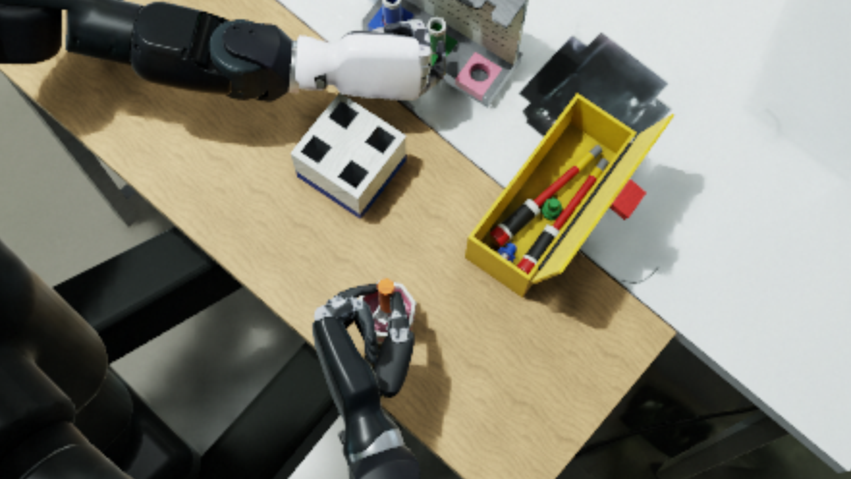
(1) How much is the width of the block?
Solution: 106mm
